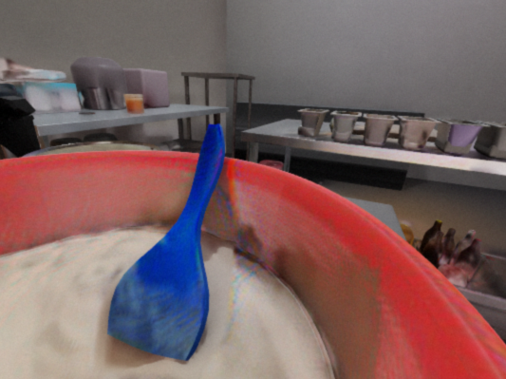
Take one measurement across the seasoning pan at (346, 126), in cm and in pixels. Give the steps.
Real size ≈ 11.1 cm
Edges: (346, 112), (346, 142)
Apparent size = 142 - 112 = 30 px
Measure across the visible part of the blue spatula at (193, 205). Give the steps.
Real size ≈ 17.6 cm
Edges: (145, 351), (220, 125)
Apparent size = √((220 - 145)² + (351 - 125)²) = 238 px
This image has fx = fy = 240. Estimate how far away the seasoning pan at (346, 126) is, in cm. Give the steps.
Depth = focal length × real size / apparent size = 240 × 11.1 / 30 = 88.8 cm
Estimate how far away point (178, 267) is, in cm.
16.2
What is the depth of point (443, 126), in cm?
81.7
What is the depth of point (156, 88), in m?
1.76
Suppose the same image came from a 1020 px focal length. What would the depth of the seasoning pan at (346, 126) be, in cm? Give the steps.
Depth = focal length × real size / apparent size = 1020 × 11.1 / 30 = 377.4 cm
